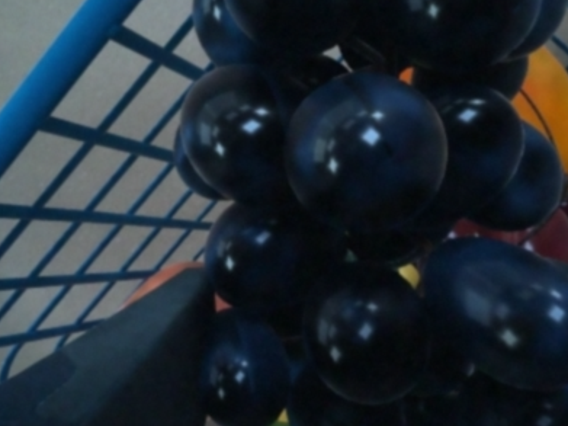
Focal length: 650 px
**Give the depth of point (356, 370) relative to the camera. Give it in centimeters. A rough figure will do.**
8 centimeters.

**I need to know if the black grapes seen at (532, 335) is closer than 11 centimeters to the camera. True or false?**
True.

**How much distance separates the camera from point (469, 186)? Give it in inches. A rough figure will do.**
3 inches.

